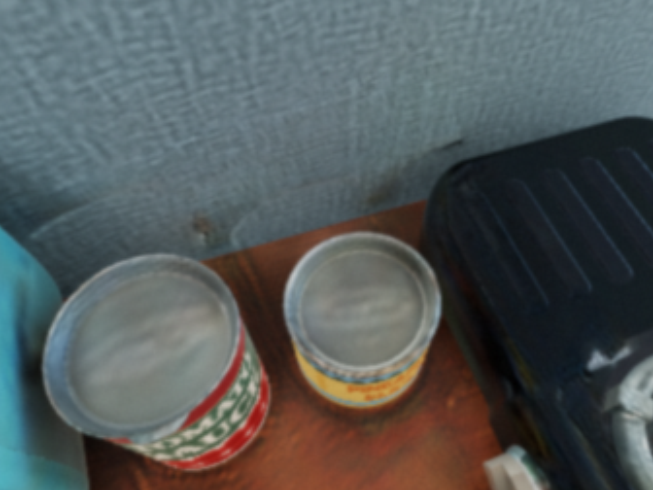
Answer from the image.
What's the depth of point (282, 20) in this frame (inches)?
Answer:
7.6
Determine whether the yellow pineapple can seen at (376, 286) is located at a distance greater than 16 in from the camera.
Answer:
no
Distance of the yellow pineapple can seen at (376, 286) relative to point (453, 312) (inches)?
Answer:
2.0
So how far away from us is the tomato sauce can seen at (181, 364) in this picture (inches)?
Answer:
7.2
Estimate the real-world distance between point (282, 20) and the tomato sauce can seen at (181, 364). I need it in inches.
Answer:
5.1
From the camera, how far is point (453, 312) (inches)?
Answer:
9.8
